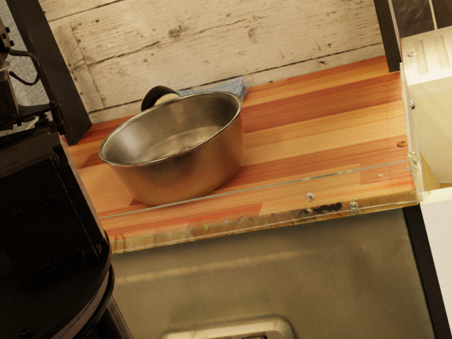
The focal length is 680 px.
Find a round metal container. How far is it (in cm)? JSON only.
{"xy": [153, 165], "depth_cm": 48.3}
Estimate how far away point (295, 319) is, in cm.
51.1
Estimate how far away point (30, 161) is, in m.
0.241
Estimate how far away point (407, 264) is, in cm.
46.8
